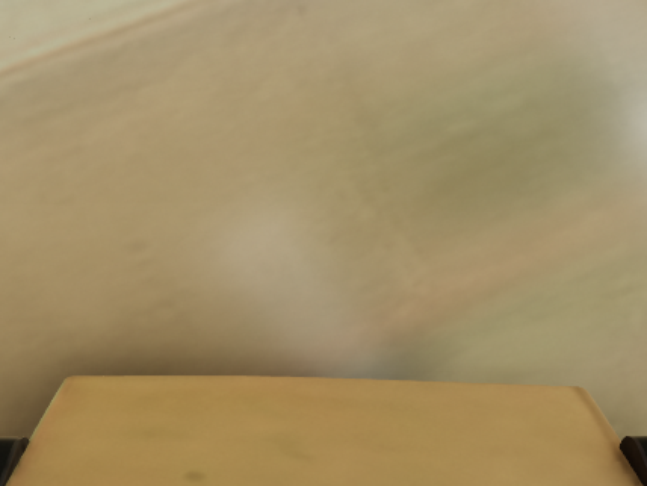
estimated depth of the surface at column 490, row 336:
154 millimetres
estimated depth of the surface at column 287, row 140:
148 millimetres
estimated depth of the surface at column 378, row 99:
152 millimetres
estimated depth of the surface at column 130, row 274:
142 millimetres
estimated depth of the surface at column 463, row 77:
155 millimetres
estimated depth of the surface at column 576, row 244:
158 millimetres
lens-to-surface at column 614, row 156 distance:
160 millimetres
